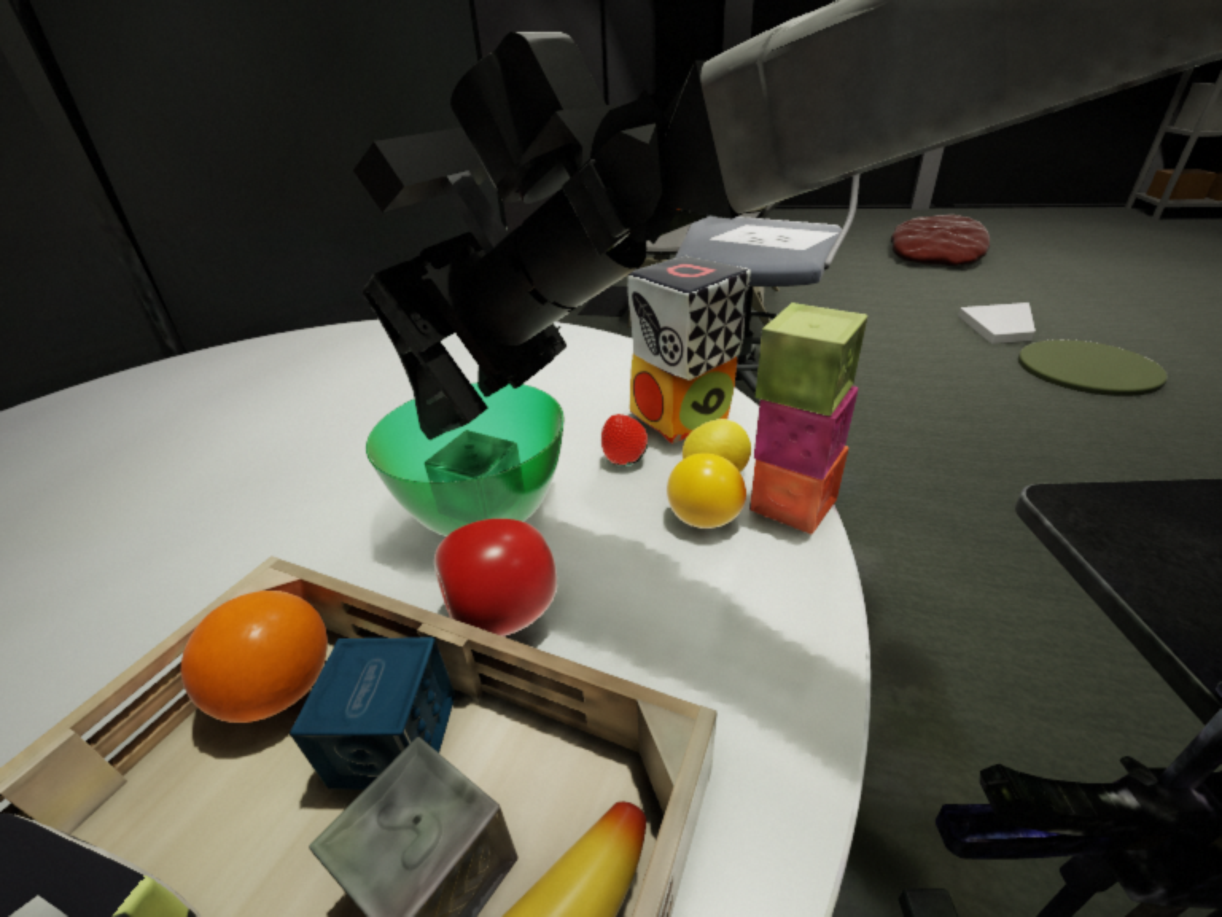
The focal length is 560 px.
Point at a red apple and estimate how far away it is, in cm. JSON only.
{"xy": [509, 585], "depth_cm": 32.8}
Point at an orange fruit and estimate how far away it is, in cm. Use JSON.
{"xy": [287, 640], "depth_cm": 30.3}
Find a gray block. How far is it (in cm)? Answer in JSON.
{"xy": [436, 838], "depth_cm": 22.3}
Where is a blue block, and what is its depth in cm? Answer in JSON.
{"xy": [382, 674], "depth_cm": 28.5}
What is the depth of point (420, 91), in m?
1.676
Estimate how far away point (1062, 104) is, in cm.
17.3
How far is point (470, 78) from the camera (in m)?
0.275
